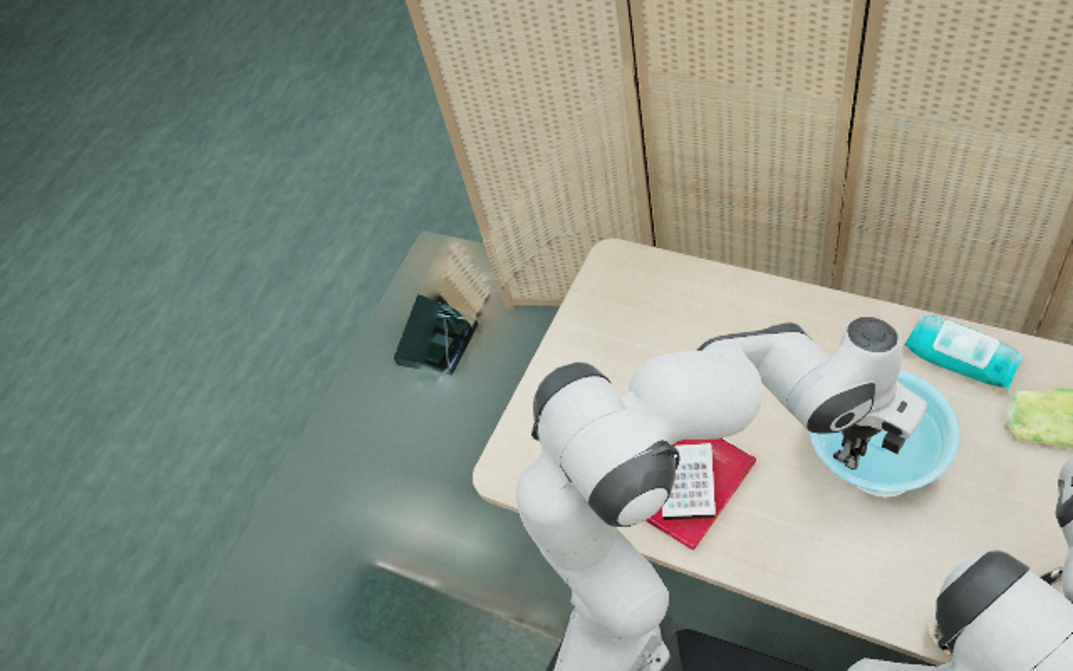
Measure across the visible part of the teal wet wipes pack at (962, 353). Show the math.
Physical size ≈ 9.0 cm
Edges: (955, 372), (972, 329)
Apparent size = √((972 - 955)² + (372 - 329)²) = 46 px
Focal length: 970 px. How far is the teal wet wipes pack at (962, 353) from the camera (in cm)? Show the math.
Depth = focal length × physical size / apparent size = 970 × 9.0 / 46 = 189.8 cm
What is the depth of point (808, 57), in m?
2.01
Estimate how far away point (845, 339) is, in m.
1.35
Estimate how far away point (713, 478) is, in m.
1.83
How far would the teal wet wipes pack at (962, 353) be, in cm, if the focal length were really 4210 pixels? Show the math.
Depth = focal length × physical size / apparent size = 4210 × 9.0 / 46 = 823.7 cm
